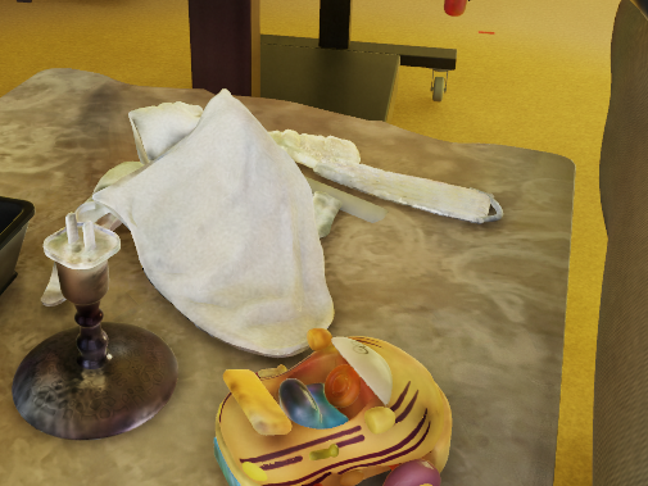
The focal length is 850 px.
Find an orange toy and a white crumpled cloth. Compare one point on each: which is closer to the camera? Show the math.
Orange toy: at (339, 410), depth ~ 43.0 cm
White crumpled cloth: at (199, 175), depth ~ 57.6 cm
Depths: 43.0 < 57.6
Answer: orange toy
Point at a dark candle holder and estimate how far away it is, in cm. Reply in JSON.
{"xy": [125, 364], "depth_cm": 48.7}
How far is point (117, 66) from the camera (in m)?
2.319
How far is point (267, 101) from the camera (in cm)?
82.0
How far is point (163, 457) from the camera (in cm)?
45.0
